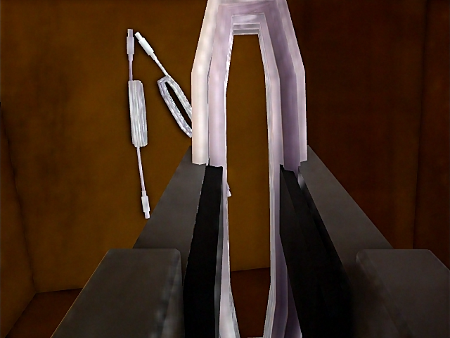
Q1. From the wrist camera view, how far is the white cable hank at <137, 85> from the fingertips (centimeters)? Roughly is fine. Tell me briefly.
A1. The fingertips are 38 cm from the white cable hank at <137, 85>.

